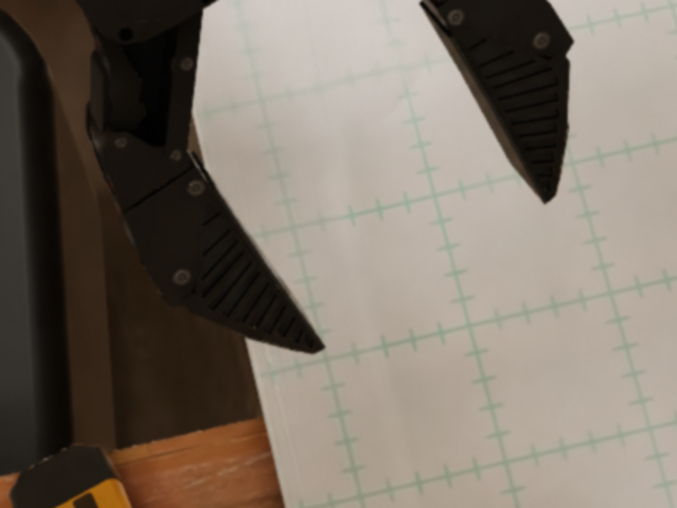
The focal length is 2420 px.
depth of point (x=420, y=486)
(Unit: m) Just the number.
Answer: 0.807
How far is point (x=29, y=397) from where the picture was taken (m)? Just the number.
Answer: 1.241
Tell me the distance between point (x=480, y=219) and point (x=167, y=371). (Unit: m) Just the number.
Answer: 0.768
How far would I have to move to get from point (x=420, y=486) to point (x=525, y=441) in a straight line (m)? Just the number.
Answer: 0.038
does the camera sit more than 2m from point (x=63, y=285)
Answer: no
